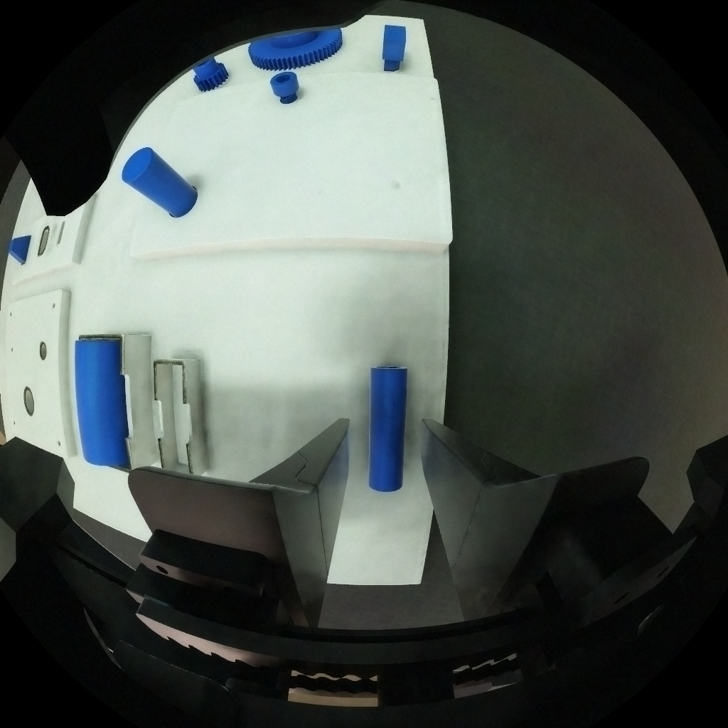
(1) Measure how far the thin blue cylinder @ [385, 465] and the thick blue cylinder @ [96, 409] are from each other. (in cm) Reply in plain English.
Solution: Measured in 3D, the distance from the thin blue cylinder @ [385, 465] to the thick blue cylinder @ [96, 409] is 13.0 cm.
(2) Distance from the blue upright peg @ [156, 175] to the small blue fastener @ [280, 89] in cm? Reply in plain English.
Solution: Taking depth into account, the small blue fastener @ [280, 89] and the blue upright peg @ [156, 175] are 6.9 cm apart.
(3) Are the camera and the blue upright peg @ [156, 175] less than 16 cm apart?
Solution: Yes.
(4) Looking at this photo, what's the depth of the small blue fastener @ [280, 89] in cm? Reply in plain English.
Solution: The image puts the small blue fastener @ [280, 89] at a depth of 8.9 cm.
